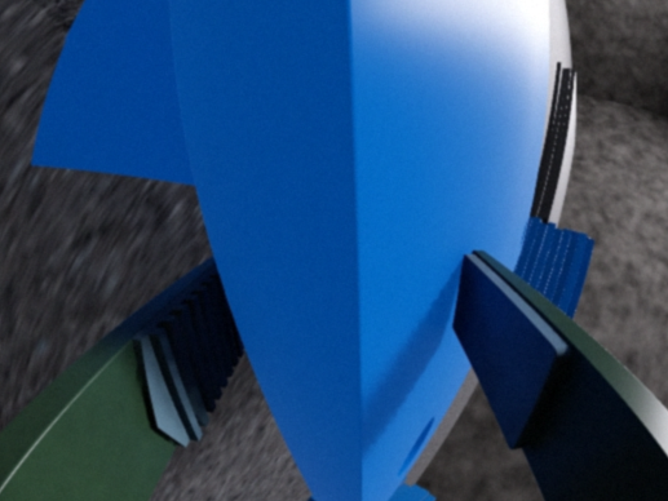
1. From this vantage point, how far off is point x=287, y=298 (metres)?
About 0.047 metres from the camera.
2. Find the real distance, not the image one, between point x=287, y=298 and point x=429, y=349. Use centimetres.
About 4.8 centimetres, straight-line.
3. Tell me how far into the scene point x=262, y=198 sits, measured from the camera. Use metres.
It's 0.040 metres away.
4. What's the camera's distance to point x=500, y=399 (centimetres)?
Roughly 4.8 centimetres from the viewpoint.
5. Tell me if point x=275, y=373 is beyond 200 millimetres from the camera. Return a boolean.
False
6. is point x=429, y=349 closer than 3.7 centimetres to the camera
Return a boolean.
False
